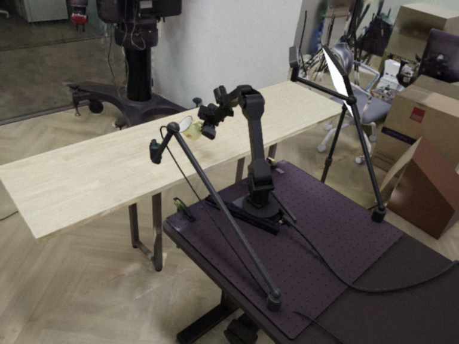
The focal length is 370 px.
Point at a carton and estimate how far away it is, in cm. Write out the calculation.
Position in the image: (419, 183)
Edge pixels: (395, 162), (454, 223)
Size in the image = sqrt((454 - 395)^2 + (223 - 162)^2) = 85 px
True size ≈ 55.5 cm
Distance from the camera = focal length * true size / size in the image = 370 * 55.5 / 85 = 241.6 cm
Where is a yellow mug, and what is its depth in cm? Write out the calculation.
Position in the image: (193, 128)
Edge pixels: (185, 136), (196, 120)
Size in the image = sqrt((196 - 185)^2 + (136 - 120)^2) = 19 px
True size ≈ 9.3 cm
Distance from the camera = focal length * true size / size in the image = 370 * 9.3 / 19 = 181.1 cm
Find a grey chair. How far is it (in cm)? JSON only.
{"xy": [381, 109], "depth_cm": 305.5}
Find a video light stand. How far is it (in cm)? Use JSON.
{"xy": [326, 168], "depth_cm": 192.7}
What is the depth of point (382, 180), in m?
2.998
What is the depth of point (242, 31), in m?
3.047
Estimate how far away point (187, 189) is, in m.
2.677
